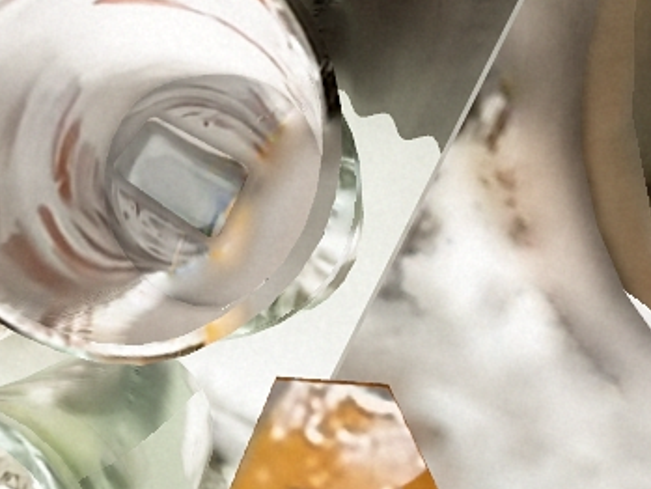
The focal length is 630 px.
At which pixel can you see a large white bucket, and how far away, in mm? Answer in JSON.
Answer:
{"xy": [10, 215], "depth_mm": 467}

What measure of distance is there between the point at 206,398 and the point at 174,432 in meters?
0.20

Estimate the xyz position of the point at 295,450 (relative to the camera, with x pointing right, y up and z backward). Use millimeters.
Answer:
(-7, -50, -147)

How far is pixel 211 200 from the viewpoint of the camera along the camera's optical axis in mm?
593

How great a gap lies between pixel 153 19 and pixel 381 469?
453 mm

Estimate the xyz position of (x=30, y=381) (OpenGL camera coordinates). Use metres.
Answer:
(-0.310, -0.147, -0.667)

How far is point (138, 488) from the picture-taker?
62.3 cm

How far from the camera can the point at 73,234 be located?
53.7 centimetres

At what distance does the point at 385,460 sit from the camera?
0.478 ft

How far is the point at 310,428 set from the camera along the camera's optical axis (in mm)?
147

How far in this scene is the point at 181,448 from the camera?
0.78 meters

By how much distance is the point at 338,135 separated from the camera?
39.3 centimetres

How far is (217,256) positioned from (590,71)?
0.49 m

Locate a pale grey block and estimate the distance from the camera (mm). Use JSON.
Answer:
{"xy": [170, 153], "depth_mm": 596}

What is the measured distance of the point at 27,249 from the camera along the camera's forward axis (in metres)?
0.47
